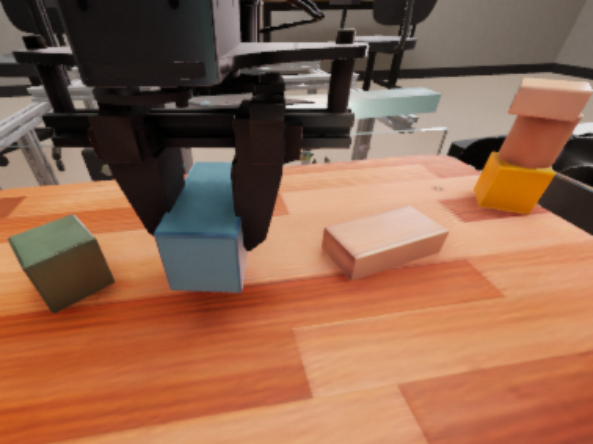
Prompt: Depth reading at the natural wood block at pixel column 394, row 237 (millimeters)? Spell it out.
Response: one hundred fifty-four millimetres

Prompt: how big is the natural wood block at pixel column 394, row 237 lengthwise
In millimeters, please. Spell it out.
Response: sixty-two millimetres

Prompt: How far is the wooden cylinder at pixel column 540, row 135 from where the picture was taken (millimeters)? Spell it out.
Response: one hundred seventy-three millimetres

